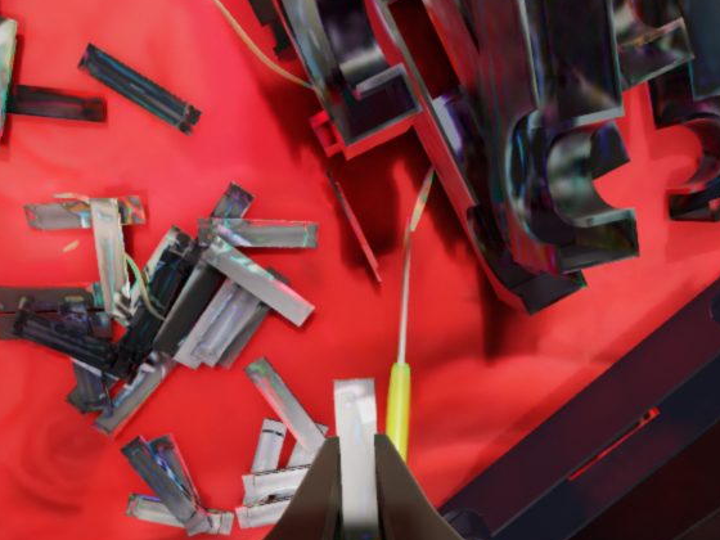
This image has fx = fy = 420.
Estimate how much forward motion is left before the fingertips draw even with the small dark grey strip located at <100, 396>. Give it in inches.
2.2 in

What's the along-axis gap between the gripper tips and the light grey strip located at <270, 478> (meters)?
0.047 m

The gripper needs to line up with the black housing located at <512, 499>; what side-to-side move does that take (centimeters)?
5.8 cm to the right

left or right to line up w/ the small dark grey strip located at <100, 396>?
left

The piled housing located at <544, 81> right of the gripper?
yep

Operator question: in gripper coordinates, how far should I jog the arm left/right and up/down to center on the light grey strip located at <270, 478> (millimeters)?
35 mm to the left, 60 mm down

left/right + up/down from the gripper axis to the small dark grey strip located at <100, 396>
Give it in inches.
3.8 in to the left, 0.9 in down

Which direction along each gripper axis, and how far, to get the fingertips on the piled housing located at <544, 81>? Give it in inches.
2.3 in to the right, 3.4 in up, 2.2 in forward

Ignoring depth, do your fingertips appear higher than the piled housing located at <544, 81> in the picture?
nope

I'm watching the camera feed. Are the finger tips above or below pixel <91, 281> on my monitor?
below

